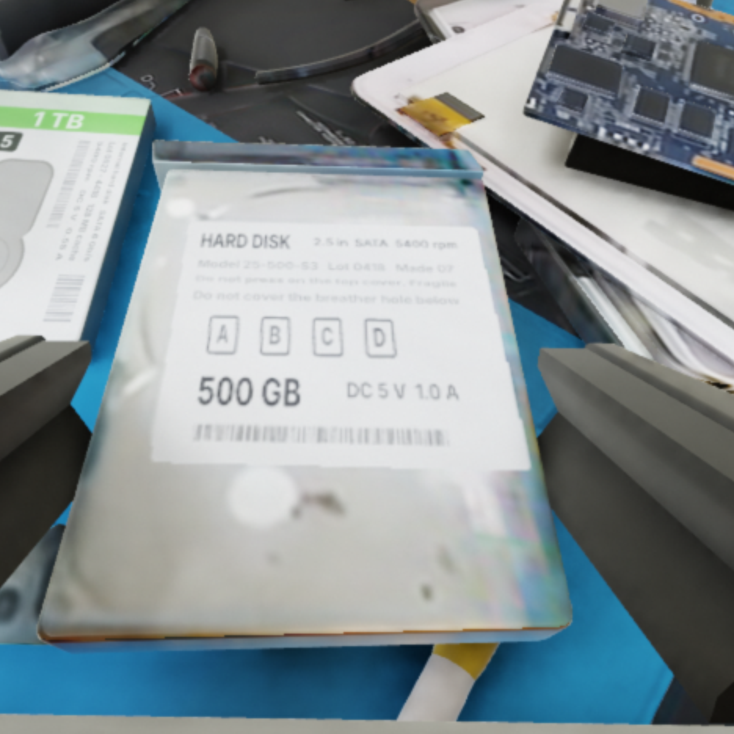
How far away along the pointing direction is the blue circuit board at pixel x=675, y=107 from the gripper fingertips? The blue circuit board at pixel x=675, y=107: 2.7 in.
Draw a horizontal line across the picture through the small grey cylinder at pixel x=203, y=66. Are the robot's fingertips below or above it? In the picture, the robot's fingertips are below the small grey cylinder at pixel x=203, y=66.
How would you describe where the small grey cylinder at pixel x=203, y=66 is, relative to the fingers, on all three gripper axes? To get to the small grey cylinder at pixel x=203, y=66: 1.7 in to the left, 3.1 in up and 5.5 in forward.
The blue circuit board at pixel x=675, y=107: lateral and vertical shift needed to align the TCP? Adjust 3.7 in to the right and 2.2 in up.
